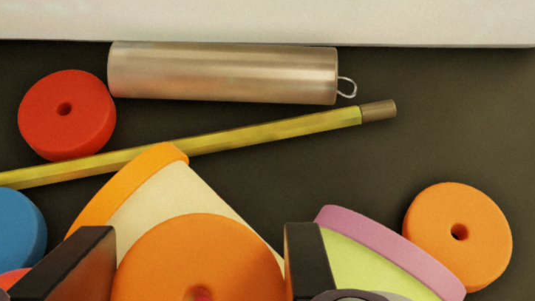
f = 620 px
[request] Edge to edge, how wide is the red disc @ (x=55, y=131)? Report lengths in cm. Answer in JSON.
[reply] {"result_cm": 3}
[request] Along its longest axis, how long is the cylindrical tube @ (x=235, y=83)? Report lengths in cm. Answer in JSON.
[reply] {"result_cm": 9}
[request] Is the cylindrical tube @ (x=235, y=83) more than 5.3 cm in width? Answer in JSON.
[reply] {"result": false}
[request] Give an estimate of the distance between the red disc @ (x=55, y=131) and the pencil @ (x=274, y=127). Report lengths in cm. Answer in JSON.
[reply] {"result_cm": 8}
